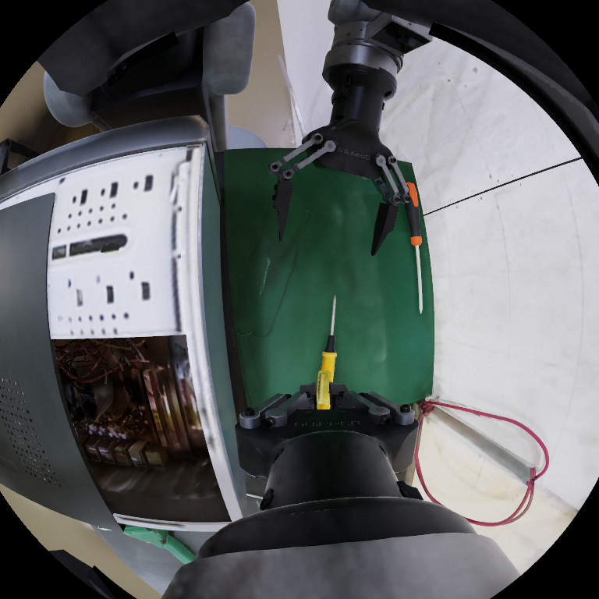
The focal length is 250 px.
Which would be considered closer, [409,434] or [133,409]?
[409,434]

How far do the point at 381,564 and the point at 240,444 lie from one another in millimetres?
101

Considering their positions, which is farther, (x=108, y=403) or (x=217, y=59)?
(x=108, y=403)

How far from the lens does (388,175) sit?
0.20m

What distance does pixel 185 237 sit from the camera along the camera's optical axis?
0.14 m

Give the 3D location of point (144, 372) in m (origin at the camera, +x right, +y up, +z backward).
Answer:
(-0.189, -0.089, -0.249)

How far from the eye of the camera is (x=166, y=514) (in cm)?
16.2

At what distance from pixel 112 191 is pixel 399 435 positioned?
9.03 inches

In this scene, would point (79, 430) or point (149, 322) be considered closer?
point (149, 322)

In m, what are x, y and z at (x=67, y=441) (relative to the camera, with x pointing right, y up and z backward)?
(-0.201, -0.123, -0.117)

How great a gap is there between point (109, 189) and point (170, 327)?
11.3cm

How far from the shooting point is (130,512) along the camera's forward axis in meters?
0.15

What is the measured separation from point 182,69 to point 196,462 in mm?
510

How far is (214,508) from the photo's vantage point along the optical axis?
187mm

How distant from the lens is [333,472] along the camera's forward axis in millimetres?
55

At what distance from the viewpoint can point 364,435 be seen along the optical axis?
0.08 metres

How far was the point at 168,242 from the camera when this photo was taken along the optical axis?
0.462 ft

